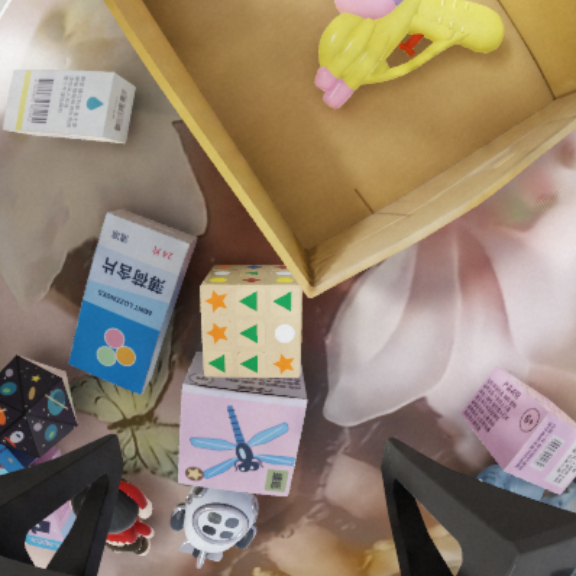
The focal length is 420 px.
| true distance the blue medicine box at (125, 333) to the wooden puzzle cube at (245, 311) (inches) | 3.1 |
| point (203, 38) camera depth (inches) | 8.3 |
| point (280, 423) → point (203, 38) length (inches) | 8.8 |
| range point (87, 300) to point (285, 491) (inches) | 6.4 |
